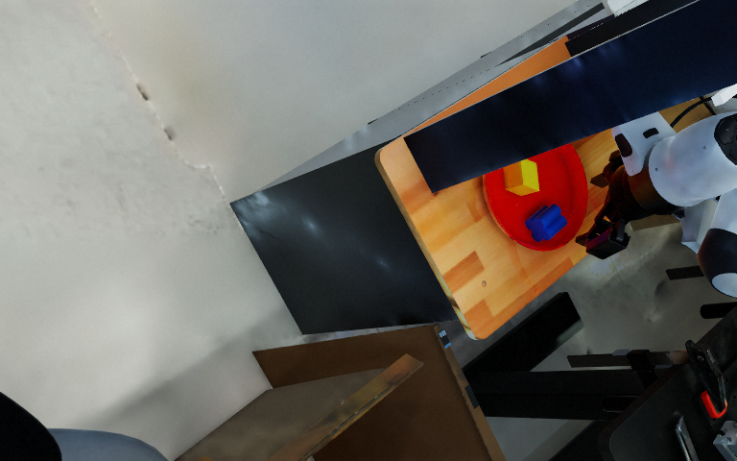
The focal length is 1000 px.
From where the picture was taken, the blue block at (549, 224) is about 136 centimeters away.
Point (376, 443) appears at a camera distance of 166 centimeters.
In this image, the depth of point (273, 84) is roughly 187 centimeters.
